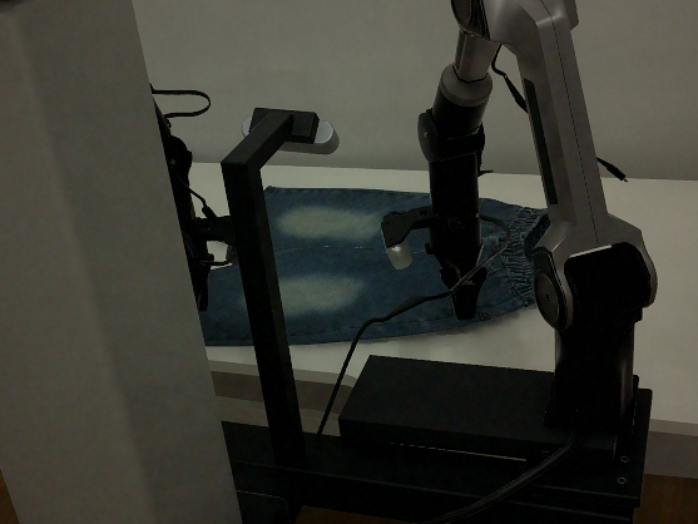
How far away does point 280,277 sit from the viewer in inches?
58.44

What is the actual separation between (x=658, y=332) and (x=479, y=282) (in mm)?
239

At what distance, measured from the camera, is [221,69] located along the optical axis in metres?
1.832

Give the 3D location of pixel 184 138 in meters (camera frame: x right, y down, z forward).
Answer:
(-0.304, -0.229, 1.923)

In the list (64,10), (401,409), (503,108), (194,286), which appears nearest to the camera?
(64,10)

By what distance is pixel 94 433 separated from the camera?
0.682 meters

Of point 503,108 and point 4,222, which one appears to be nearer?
point 4,222

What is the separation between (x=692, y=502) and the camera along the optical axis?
6.706 ft

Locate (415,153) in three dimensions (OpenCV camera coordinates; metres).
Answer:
(0.116, -0.189, 1.818)

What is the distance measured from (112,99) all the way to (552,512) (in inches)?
21.12

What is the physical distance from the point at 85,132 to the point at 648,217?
3.646 ft

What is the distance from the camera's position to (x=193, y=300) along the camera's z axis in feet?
2.449

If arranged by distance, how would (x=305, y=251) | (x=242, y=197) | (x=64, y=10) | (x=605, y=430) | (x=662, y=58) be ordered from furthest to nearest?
(x=662, y=58)
(x=305, y=251)
(x=605, y=430)
(x=242, y=197)
(x=64, y=10)

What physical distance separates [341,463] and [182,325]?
322 mm

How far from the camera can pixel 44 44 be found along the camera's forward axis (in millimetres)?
562

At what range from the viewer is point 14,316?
65.1 centimetres

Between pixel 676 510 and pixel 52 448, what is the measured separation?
1.608 meters

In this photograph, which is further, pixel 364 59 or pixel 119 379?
pixel 364 59

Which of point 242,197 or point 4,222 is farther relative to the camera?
point 242,197

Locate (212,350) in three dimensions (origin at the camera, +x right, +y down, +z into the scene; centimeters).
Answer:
(-17.9, 11.6, 135.7)

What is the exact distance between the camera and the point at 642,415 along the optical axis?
3.248 feet

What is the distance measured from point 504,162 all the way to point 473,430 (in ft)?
2.913

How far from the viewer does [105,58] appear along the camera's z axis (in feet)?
2.031
